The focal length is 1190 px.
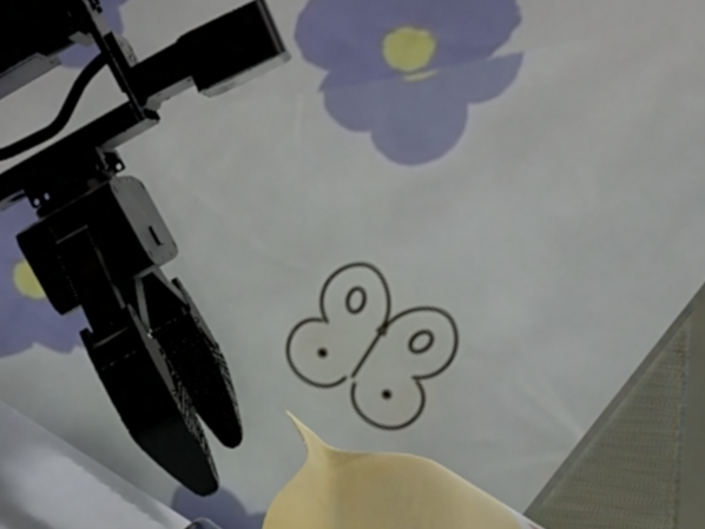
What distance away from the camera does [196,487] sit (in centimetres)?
54.8

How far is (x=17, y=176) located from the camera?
56.8 centimetres

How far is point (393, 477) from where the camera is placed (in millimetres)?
210

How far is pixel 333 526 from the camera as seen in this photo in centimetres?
19.5

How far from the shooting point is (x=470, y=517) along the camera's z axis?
0.635 ft

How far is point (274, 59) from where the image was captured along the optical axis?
56.5 cm

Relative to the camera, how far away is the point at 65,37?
573 mm

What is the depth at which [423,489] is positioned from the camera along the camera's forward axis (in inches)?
7.97
